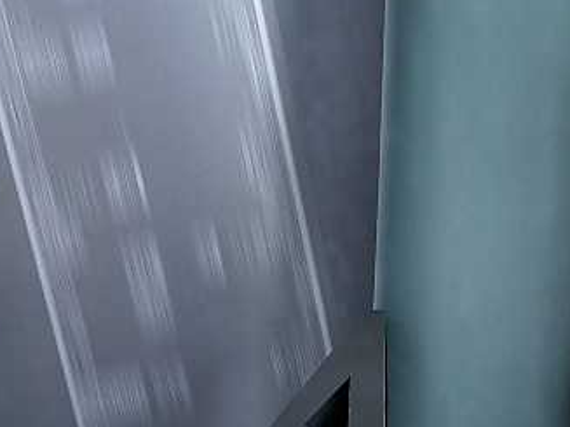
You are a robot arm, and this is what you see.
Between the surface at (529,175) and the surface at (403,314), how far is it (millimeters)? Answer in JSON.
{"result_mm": 13}
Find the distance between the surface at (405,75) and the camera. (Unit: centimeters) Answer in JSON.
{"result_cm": 8.4}
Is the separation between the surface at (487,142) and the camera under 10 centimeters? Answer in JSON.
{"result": true}
